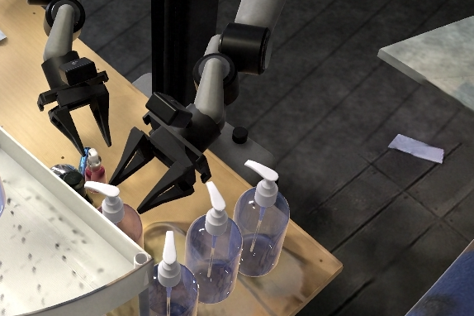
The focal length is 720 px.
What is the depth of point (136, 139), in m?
0.901
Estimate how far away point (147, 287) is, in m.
0.708
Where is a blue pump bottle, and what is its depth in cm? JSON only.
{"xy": [215, 249], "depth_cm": 88.5}
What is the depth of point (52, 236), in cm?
73.2
